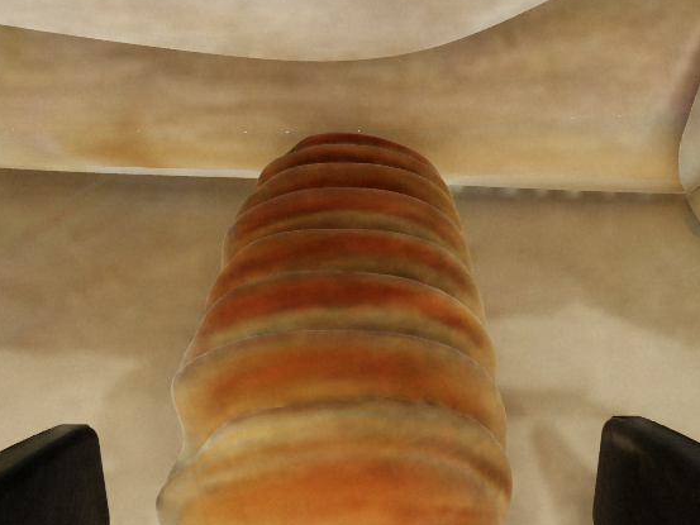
Measured in the wrist cam image, the surface at 448,137's vertical distance from the end effector's aim line is 5.4 cm up.
For the fingertips to be even with the surface at 448,137, the arm must advance 12.9 cm.
